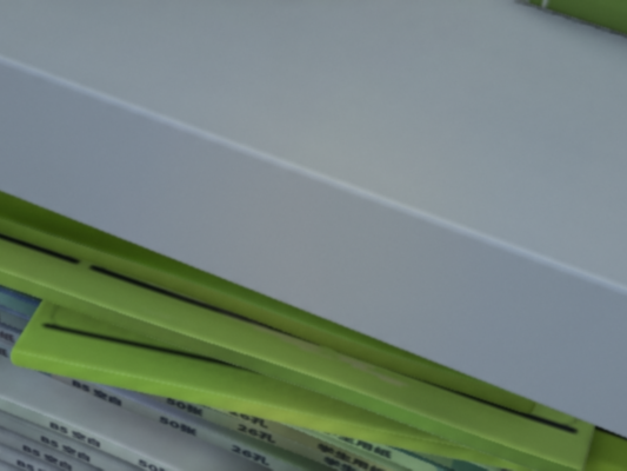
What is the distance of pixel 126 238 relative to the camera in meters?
0.180

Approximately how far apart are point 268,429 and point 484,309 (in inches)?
6.15

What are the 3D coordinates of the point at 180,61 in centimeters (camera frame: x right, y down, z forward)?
(-2.0, -2.7, 17.6)

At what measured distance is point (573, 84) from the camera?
19.1 cm

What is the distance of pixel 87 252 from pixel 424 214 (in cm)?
13.0

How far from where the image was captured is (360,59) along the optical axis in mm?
186

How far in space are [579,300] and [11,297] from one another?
0.202m

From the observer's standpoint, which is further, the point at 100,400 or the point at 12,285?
the point at 100,400

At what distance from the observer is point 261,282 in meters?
0.175

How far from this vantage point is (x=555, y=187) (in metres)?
0.166

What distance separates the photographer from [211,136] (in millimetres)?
163

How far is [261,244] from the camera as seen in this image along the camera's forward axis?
0.171 metres

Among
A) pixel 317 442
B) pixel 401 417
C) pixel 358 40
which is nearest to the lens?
pixel 358 40

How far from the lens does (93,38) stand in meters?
0.177

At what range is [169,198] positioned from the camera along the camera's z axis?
0.172 m

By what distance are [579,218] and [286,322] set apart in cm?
11.1

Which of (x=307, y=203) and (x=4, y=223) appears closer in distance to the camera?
(x=307, y=203)

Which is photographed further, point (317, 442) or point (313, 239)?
point (317, 442)

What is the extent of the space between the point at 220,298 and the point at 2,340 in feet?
0.311

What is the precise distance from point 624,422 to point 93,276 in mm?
143

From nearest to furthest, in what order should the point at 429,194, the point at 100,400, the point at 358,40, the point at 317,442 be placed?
the point at 429,194 < the point at 358,40 < the point at 317,442 < the point at 100,400

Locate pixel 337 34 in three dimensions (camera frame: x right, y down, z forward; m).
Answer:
(0.004, -0.033, 0.191)

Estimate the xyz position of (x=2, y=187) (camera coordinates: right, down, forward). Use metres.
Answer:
(-0.050, -0.008, 0.184)
